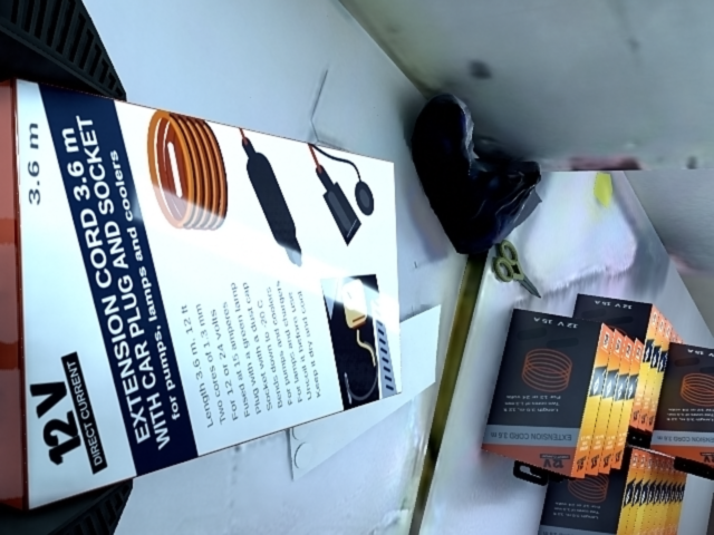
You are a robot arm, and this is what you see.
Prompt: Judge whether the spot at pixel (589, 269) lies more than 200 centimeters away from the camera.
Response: No.

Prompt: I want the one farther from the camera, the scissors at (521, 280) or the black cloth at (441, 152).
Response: The scissors.

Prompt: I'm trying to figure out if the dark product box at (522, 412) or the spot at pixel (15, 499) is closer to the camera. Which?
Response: The spot at pixel (15, 499).

